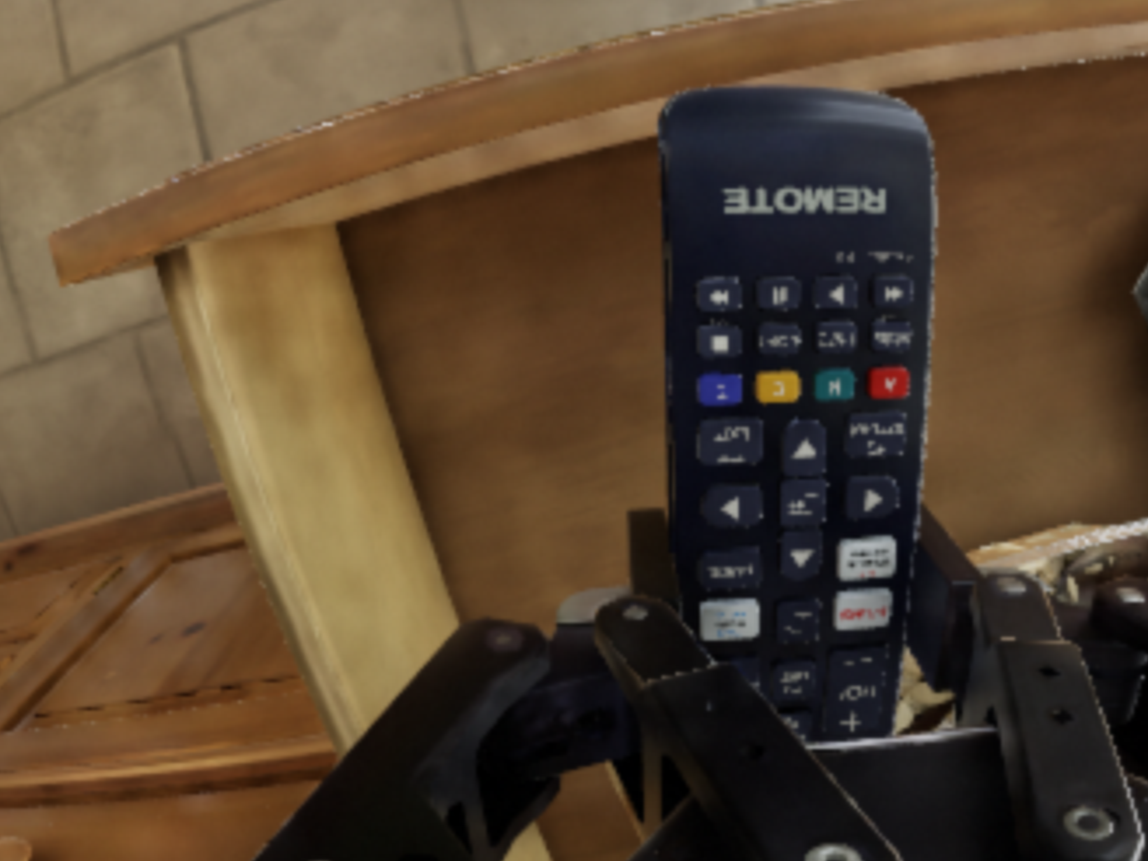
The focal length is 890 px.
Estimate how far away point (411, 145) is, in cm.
17.7
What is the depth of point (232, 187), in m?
0.18
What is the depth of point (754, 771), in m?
0.09
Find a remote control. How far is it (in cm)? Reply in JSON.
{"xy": [771, 467], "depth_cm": 14.2}
